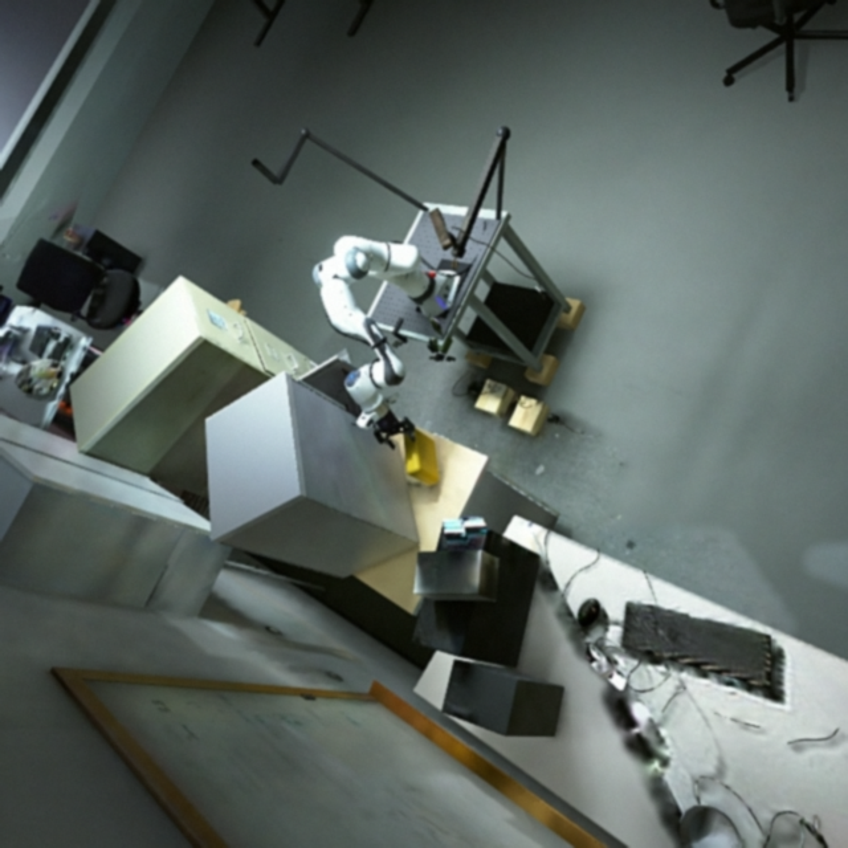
The breadth of the keyboard at (644, 636) is about 0.14 metres.
The longest measurement of the box at (476, 574) is around 0.25 metres.
The span of the box at (476, 574) from edge to edge is 0.15 metres.
distance from the keyboard at (644, 636) to the box at (476, 574) is roughly 0.62 metres
